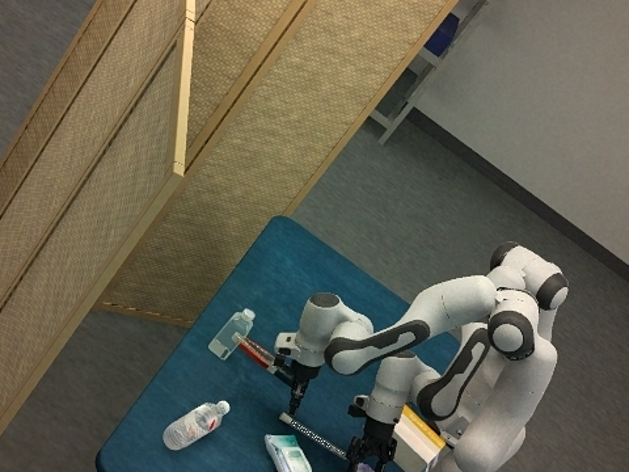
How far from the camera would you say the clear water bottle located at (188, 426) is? 2.94 metres
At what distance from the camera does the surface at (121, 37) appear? 2.73 metres
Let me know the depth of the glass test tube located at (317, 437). 3.27 metres
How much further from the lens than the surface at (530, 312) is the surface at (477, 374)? 0.64 metres
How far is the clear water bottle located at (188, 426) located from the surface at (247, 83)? 1.25 metres
